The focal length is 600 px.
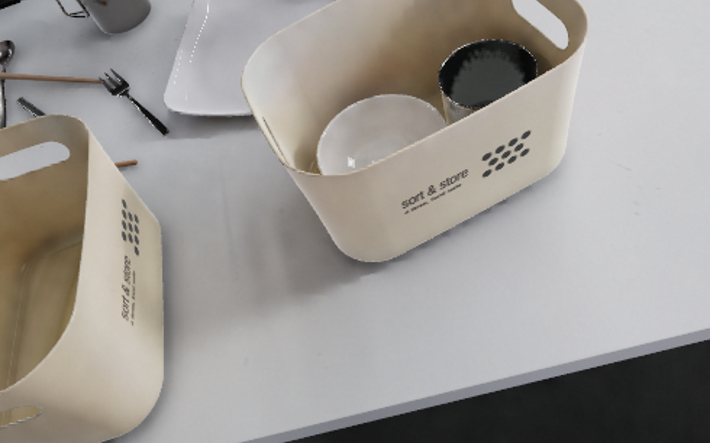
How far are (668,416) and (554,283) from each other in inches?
31.16

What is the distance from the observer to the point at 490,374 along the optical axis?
1.468 feet

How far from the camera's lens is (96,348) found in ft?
1.335

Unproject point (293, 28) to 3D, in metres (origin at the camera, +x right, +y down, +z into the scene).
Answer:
(-0.052, -0.162, 0.494)

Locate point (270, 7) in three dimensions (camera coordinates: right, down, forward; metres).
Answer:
(-0.108, -0.272, 0.750)

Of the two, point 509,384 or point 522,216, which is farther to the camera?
point 522,216

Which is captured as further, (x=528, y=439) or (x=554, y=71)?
(x=528, y=439)

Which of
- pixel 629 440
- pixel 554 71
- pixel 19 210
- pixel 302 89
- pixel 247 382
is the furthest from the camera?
pixel 629 440

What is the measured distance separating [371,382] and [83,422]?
0.211 metres

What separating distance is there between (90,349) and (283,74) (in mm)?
268

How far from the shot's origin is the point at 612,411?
111.2 centimetres

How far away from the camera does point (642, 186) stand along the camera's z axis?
1.645 feet

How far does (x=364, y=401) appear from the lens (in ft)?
1.502

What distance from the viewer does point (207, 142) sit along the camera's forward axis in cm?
65.0

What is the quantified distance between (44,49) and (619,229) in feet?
2.545

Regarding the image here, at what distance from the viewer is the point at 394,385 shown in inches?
18.07

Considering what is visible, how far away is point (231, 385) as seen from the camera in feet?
1.607
